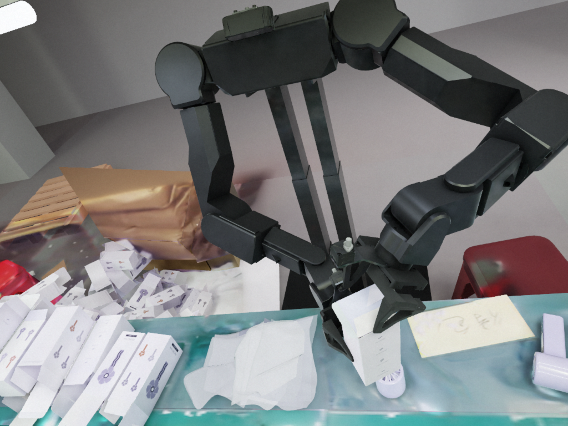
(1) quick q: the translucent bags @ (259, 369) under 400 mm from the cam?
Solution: no
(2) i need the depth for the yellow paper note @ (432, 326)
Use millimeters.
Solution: 835 mm
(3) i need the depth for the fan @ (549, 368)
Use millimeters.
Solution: 661 mm
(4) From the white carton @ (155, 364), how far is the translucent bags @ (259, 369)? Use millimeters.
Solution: 262 mm
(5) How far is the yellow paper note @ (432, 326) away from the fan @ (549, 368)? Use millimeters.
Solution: 221 mm
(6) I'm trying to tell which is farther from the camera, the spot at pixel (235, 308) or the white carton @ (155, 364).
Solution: the spot at pixel (235, 308)
